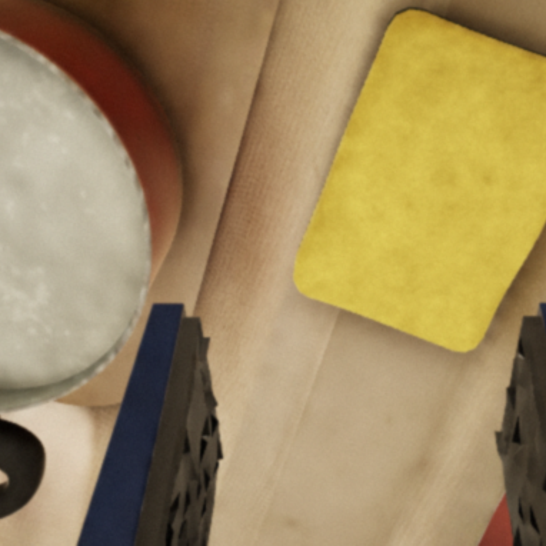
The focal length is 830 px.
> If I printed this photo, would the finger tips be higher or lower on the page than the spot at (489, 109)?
lower
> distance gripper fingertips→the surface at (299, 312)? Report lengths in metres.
0.215 m
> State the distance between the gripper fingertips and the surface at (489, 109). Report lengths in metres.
0.166 m
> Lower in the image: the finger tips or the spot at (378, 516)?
the spot at (378, 516)
